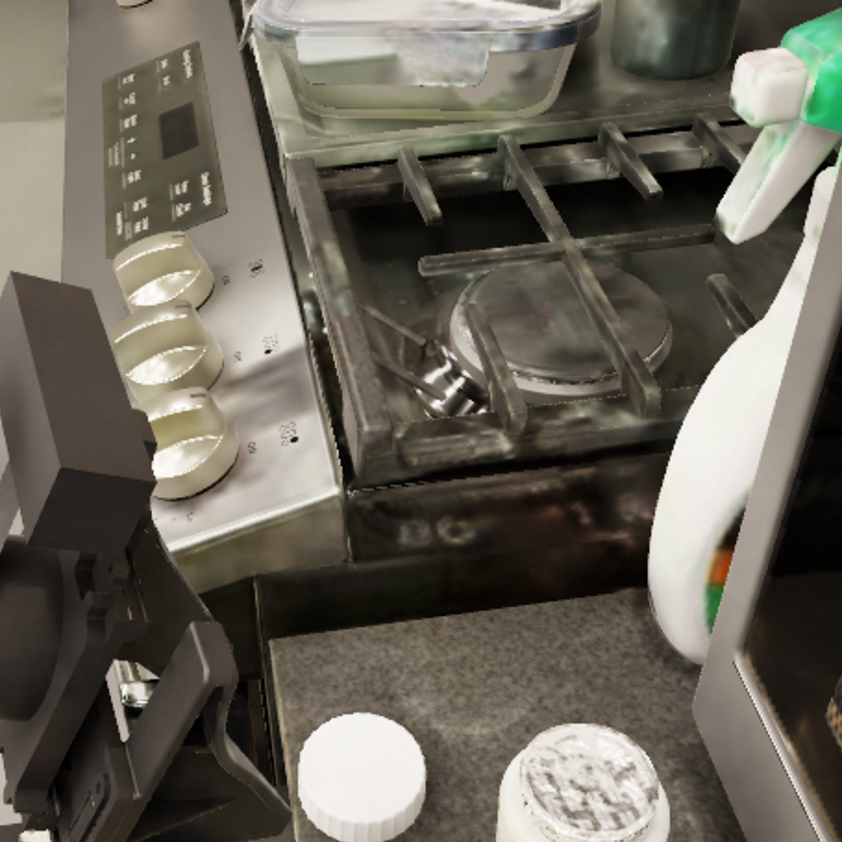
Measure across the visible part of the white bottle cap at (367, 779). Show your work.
Real size ≈ 5.1 cm
Edges: (297, 779), (425, 779)
Size in the image = 425 - 297 = 128 px
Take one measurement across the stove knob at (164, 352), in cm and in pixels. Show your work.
Real size ≈ 4.8 cm
Edges: (122, 369), (212, 335)
Size in the image = √((212 - 122)² + (369 - 335)²) = 96 px
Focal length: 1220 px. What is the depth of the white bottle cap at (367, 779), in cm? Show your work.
Distance = focal length × real size / size in the image = 1220 × 5.1 / 128 = 48.6 cm
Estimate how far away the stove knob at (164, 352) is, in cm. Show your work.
Distance = focal length × real size / size in the image = 1220 × 4.8 / 96 = 61.0 cm
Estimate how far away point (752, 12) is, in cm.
83.2
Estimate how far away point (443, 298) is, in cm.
70.4
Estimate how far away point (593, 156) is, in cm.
70.3
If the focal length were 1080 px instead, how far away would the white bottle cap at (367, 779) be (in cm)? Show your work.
Distance = focal length × real size / size in the image = 1080 × 5.1 / 128 = 43.0 cm
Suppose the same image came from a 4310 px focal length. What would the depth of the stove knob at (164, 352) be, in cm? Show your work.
Distance = focal length × real size / size in the image = 4310 × 4.8 / 96 = 215.5 cm
